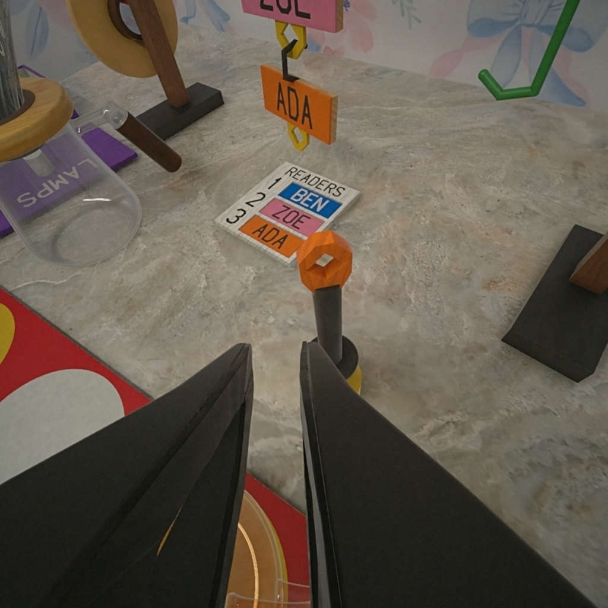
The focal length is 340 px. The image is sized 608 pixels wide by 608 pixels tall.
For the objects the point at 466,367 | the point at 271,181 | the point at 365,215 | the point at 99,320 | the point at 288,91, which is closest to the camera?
the point at 466,367

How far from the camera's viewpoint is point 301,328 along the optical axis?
261 millimetres

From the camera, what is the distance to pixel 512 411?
0.21 metres

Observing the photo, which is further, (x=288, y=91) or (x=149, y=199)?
(x=149, y=199)

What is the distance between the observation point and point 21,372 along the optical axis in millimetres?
257

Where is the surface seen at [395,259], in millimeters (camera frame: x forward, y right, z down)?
(289, 78, -38)

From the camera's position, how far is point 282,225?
0.31m

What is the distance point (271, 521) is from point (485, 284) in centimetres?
22.6

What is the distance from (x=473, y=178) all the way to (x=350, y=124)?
0.529ft

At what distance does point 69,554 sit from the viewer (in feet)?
0.09

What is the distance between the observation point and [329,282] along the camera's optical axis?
0.394ft

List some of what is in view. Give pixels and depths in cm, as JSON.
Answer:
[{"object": "ada plate", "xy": [309, 117], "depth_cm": 26.1}, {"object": "wooden ring", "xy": [36, 122], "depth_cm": 22.6}, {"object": "list", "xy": [320, 183], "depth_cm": 34.1}, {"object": "hook", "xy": [573, 3], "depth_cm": 13.0}, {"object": "glass coffee pot", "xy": [57, 216], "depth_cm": 27.1}]

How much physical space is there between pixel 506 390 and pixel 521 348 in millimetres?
32

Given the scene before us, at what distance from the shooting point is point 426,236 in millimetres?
299

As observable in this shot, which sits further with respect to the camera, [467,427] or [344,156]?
[344,156]

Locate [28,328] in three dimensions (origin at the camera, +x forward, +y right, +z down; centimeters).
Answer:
(27.9, -22.8, 2.0)

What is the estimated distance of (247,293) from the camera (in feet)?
0.93

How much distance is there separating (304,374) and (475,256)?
0.868 feet
